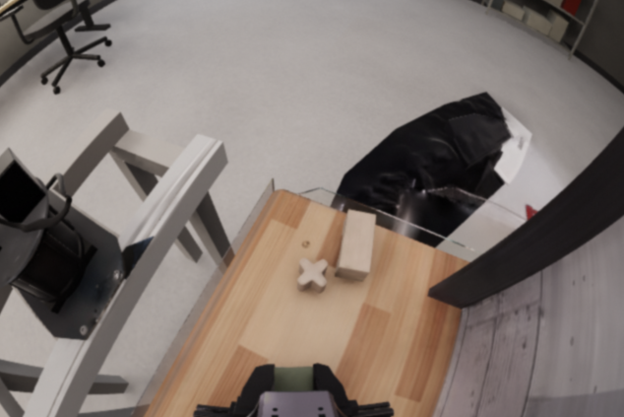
sideways and up-down gripper shift to the plain wooden arch block at <346, 267> (cm; positive means left and up) = -5.0, +5.7
remaining gripper advance to the plain wooden arch block at <346, 267> (cm) = 8.5
